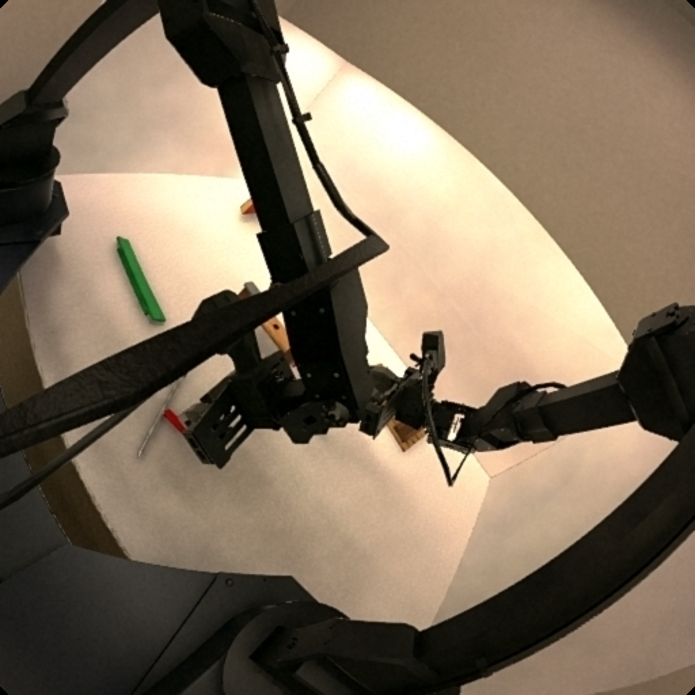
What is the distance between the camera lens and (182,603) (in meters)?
0.19

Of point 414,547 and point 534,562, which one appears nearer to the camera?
point 534,562

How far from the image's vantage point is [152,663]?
14.2cm

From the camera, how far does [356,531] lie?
1.492 ft

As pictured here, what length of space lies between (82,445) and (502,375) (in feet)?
2.46

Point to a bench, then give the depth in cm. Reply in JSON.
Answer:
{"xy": [125, 246], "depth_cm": 46.5}

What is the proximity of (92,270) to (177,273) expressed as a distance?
0.15 meters

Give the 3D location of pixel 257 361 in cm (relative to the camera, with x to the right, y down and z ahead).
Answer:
(-8.0, 1.3, 28.9)

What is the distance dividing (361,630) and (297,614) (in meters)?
0.08

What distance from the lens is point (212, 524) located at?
1.108 feet

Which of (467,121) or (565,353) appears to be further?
(467,121)

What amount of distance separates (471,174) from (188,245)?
0.60m

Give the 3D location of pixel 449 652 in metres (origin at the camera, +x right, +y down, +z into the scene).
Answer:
(0.048, 0.143, 0.106)

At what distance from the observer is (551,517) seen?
0.45 metres

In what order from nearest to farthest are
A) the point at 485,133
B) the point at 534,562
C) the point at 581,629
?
the point at 581,629
the point at 534,562
the point at 485,133

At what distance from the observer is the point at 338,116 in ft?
2.39

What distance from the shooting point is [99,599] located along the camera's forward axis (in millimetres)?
152

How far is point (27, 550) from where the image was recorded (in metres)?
0.14
